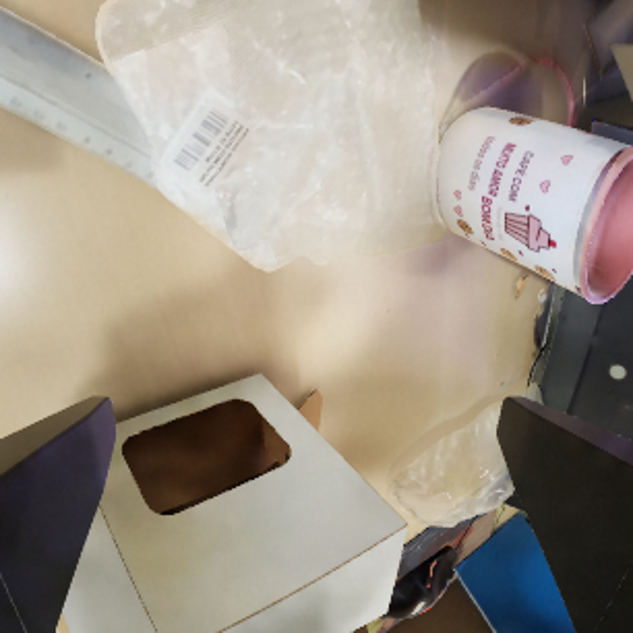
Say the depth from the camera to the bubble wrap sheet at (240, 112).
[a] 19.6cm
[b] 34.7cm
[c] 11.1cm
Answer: [a] 19.6cm
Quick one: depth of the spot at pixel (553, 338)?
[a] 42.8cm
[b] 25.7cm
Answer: [a] 42.8cm
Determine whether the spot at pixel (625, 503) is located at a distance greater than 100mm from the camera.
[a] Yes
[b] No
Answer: [b] No
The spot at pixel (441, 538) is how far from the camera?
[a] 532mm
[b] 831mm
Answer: [a] 532mm
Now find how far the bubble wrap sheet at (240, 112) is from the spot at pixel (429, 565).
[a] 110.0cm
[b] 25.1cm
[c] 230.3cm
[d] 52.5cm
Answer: [d] 52.5cm
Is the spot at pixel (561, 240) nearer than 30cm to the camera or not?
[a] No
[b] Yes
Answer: [b] Yes
